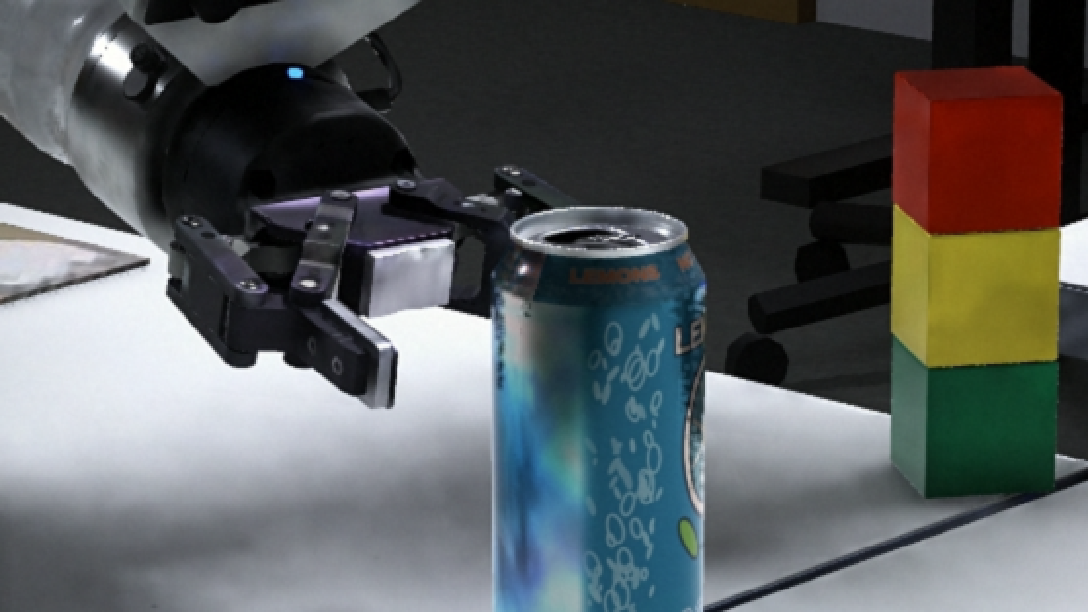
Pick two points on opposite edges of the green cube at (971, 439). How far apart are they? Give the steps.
Physical span ≈ 5.0 cm
Edges: (970, 496), (974, 364)
Span in pixels = sqrt((974 - 970)^2 + (496 - 364)^2) = 132 px
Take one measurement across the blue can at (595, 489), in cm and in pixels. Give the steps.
Physical span ≈ 6.5 cm
Edges: (492, 489), (703, 489)
Span in pixels = 703 - 492 = 211 px
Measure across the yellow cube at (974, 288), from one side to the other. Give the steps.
Physical span ≈ 4.9 cm
Edges: (973, 363), (976, 232)
Span in pixels = sqrt((976 - 973)^2 + (363 - 232)^2) = 131 px
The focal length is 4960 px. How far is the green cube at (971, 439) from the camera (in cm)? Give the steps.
Distance = focal length * physical span / span in pixels = 4960 * 5.0 / 132 = 187.9 cm
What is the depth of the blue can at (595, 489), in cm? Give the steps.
Distance = focal length * physical span / span in pixels = 4960 * 6.5 / 211 = 152.8 cm
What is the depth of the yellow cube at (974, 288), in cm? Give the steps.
Distance = focal length * physical span / span in pixels = 4960 * 4.9 / 131 = 185.5 cm
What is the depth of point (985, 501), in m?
1.812
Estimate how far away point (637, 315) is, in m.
1.491
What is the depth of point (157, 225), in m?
1.679
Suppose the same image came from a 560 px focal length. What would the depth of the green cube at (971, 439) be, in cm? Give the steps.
Distance = focal length * physical span / span in pixels = 560 * 5.0 / 132 = 21.2 cm
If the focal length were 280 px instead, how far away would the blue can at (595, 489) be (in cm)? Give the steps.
Distance = focal length * physical span / span in pixels = 280 * 6.5 / 211 = 8.6 cm
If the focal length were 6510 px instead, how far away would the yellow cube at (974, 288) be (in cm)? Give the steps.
Distance = focal length * physical span / span in pixels = 6510 * 4.9 / 131 = 243.5 cm
